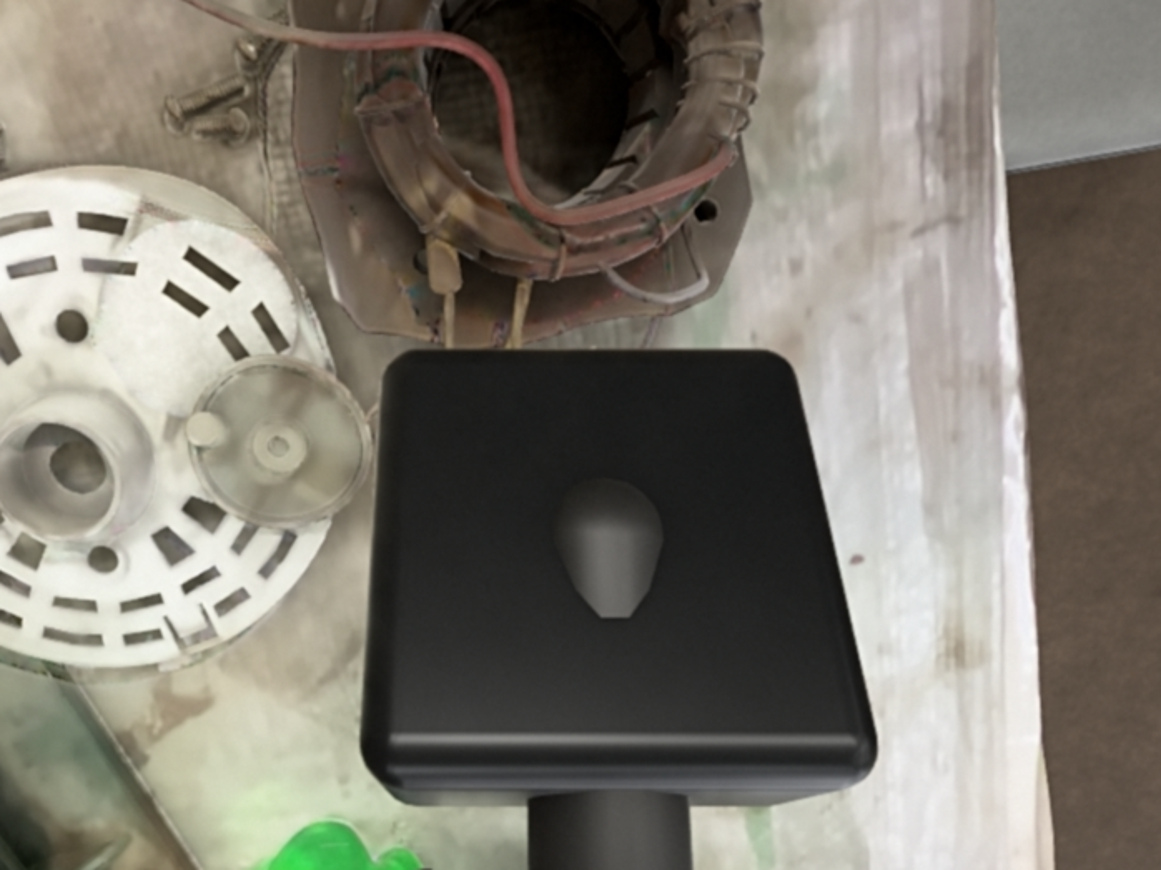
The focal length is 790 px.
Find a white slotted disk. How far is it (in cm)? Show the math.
Location: (137, 356)
Edges: (24, 176), (125, 665)
Apparent span = sqrt((125 - 24)**2 + (665 - 176)**2) = 499 px
Real span ~ 12.5 cm
Distance = focal length * real span / apparent span = 790 * 12.5 / 499 = 19.8 cm
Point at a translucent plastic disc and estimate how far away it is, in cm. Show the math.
Location: (250, 466)
Edges: (213, 377), (343, 507)
Apparent span = sqrt((343 - 213)**2 + (507 - 377)**2) = 184 px
Real span ~ 4.4 cm
Distance = focal length * real span / apparent span = 790 * 4.4 / 184 = 18.9 cm
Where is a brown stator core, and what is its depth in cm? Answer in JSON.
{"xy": [365, 20], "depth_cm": 13.3}
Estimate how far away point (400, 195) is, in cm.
13.9
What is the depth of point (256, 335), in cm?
19.3
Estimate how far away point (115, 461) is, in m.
0.186
